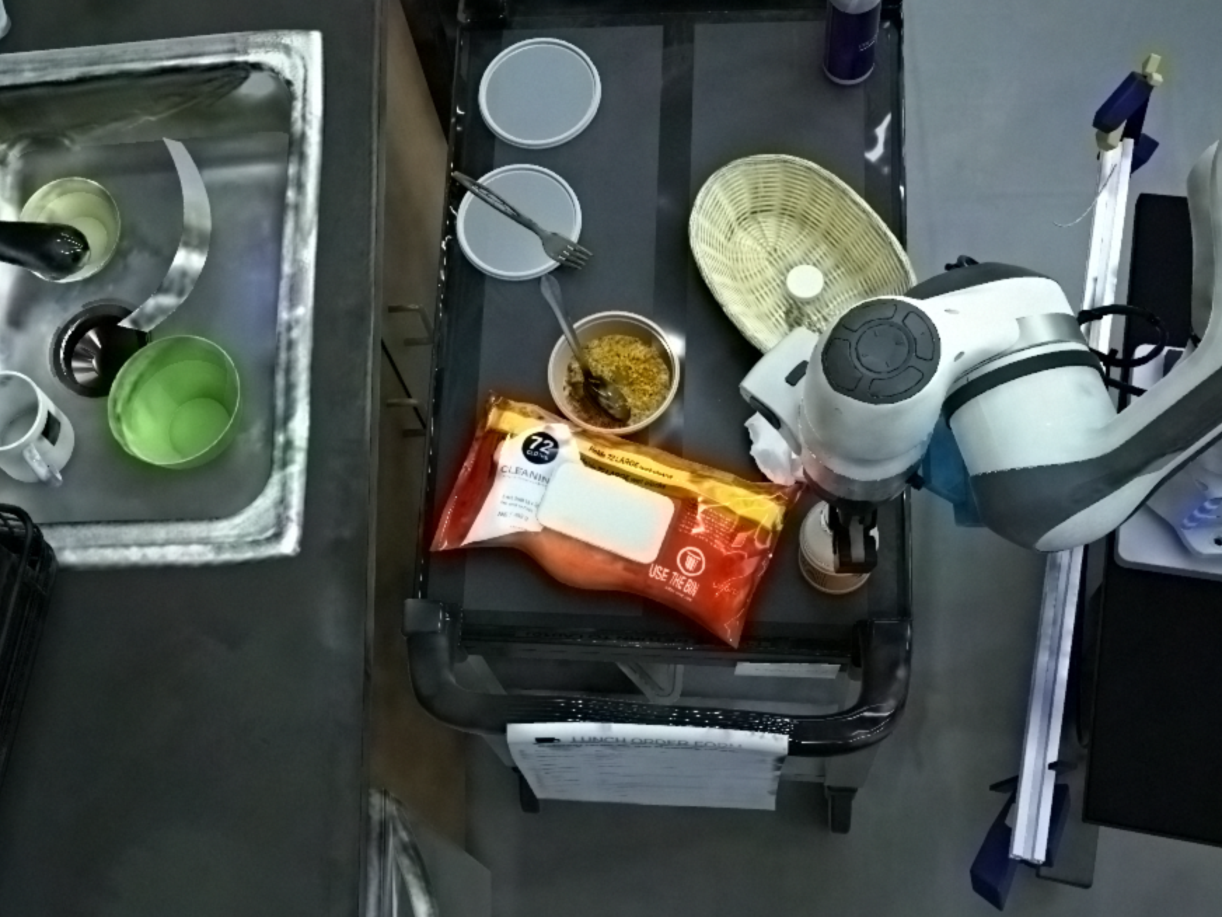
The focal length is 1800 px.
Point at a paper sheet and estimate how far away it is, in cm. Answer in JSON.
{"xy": [557, 771], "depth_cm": 156.2}
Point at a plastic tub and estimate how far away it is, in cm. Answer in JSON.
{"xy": [663, 348], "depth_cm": 163.3}
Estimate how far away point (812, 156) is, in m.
1.70
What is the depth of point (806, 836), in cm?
226.5
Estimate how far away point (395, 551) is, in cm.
188.7
